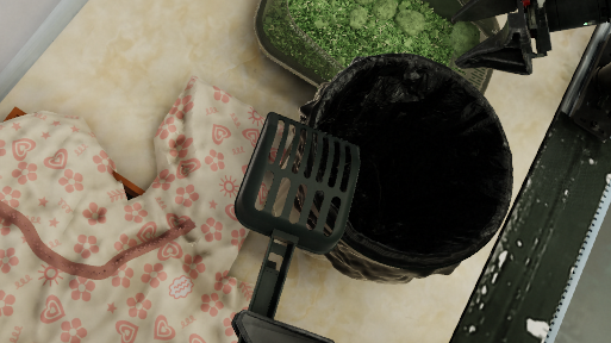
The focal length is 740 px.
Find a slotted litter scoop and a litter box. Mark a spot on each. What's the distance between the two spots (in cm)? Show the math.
Slotted litter scoop: pixel (270, 293), depth ~ 63.4 cm
Litter box: pixel (297, 48), depth ~ 104.7 cm
Offset across the image ~ 24.7 cm
Depth offset = 104.7 - 63.4 = 41.3 cm
Straight-line distance = sqrt(offset across the image**2 + depth offset**2) = sqrt(24.7**2 + 41.3**2) = 48.1 cm
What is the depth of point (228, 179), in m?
0.998
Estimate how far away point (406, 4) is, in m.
1.193
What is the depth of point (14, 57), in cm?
106.4
